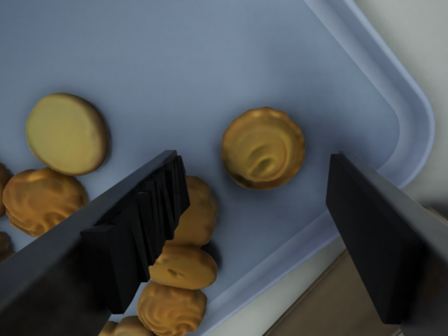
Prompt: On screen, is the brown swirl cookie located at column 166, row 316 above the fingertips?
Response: no

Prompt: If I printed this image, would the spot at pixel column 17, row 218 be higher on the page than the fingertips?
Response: no

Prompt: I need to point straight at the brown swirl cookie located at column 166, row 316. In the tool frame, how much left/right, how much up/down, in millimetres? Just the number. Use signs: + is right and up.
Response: -54, -100

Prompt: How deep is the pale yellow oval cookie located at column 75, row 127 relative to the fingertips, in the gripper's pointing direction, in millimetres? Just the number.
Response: 34

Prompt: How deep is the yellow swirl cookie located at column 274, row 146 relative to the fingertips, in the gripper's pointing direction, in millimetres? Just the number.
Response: 28

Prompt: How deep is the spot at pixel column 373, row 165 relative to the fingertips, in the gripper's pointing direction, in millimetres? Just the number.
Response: 41

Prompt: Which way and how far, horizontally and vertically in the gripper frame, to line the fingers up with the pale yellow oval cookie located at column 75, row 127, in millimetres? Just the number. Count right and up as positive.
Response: -86, 11

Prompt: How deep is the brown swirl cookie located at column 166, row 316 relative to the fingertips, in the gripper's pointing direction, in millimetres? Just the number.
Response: 25

